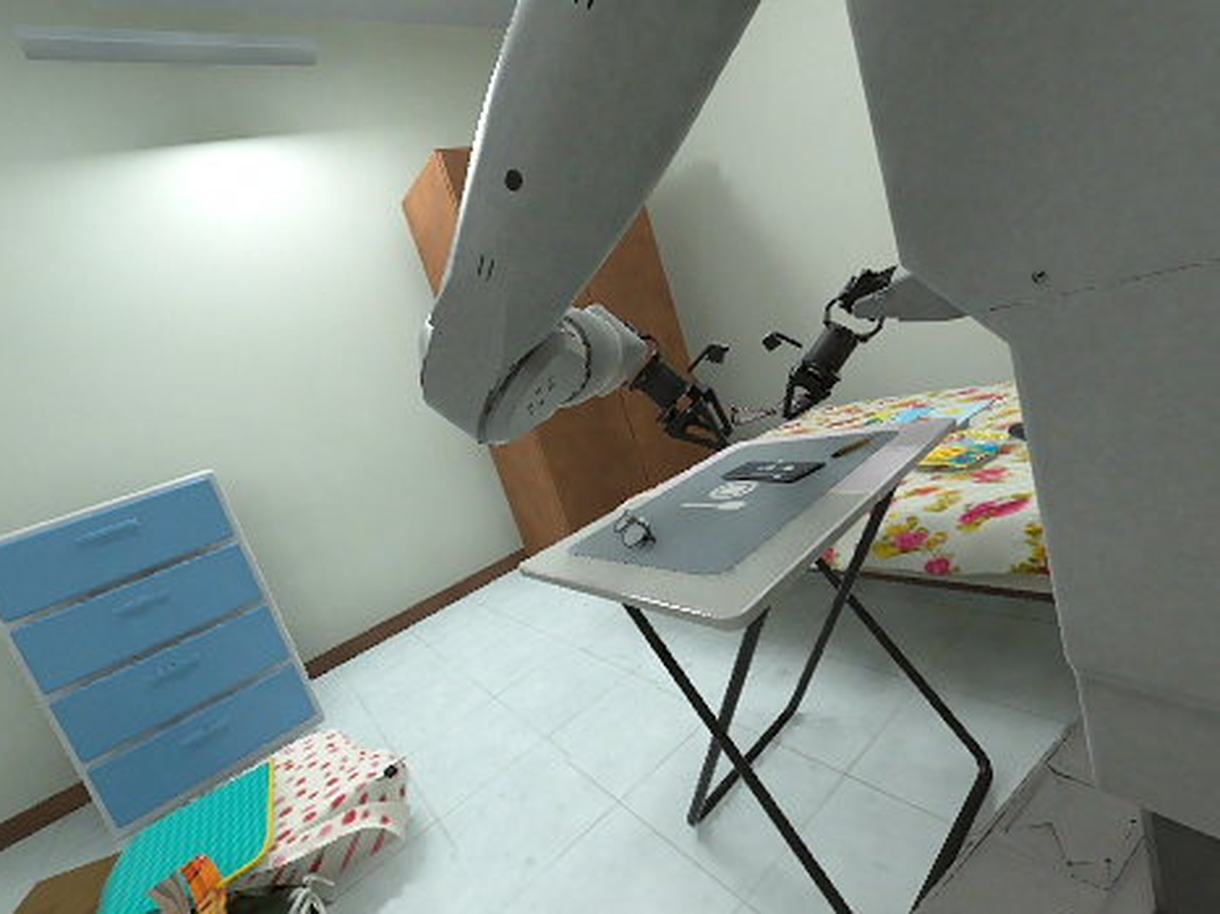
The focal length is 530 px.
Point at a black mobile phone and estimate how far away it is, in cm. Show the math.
Location: (751, 473)
Edges: (728, 472), (815, 472)
Size in pixels = 815 - 728 = 87 px
Actual size: about 14.5 cm
Distance = focal length * actual size / size in pixels = 530 * 14.5 / 87 = 88.3 cm
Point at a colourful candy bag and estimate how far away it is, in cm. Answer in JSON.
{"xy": [967, 447], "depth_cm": 110.5}
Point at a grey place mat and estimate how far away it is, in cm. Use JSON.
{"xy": [724, 518], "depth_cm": 72.8}
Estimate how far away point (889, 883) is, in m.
0.777
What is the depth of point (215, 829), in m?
1.104
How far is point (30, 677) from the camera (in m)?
1.425
